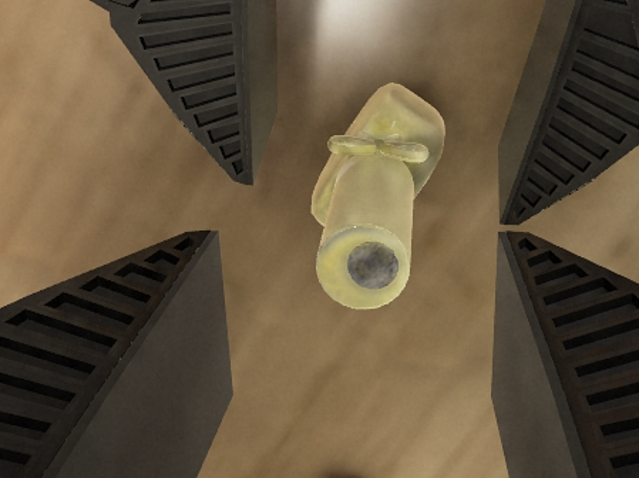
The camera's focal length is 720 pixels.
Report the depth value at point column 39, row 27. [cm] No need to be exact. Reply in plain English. The camera is separated from point column 39, row 27 by 20 cm.
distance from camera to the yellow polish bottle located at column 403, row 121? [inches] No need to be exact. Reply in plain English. The yellow polish bottle located at column 403, row 121 appears at a camera distance of 6 in.
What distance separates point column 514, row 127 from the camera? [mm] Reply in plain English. From the viewpoint of this photo, point column 514, row 127 is 158 mm away.
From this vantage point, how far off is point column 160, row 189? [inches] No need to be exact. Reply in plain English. The camera is separated from point column 160, row 189 by 8 in.
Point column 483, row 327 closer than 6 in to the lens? No.
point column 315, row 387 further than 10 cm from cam Yes.
